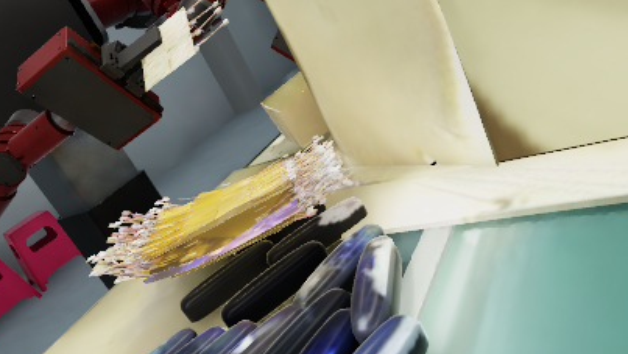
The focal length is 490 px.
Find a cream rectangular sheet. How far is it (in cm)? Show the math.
Pixel: (176, 63)
Endpoints: (144, 84), (228, 20)
Size in the image = sqrt((228 - 144)**2 + (84 - 20)**2) = 106 px
True size ~ 11.9 cm
Depth = focal length * true size / size in the image = 490 * 11.9 / 106 = 55.0 cm
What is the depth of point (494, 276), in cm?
32.2
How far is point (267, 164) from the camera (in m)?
0.785
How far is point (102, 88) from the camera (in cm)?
58.0
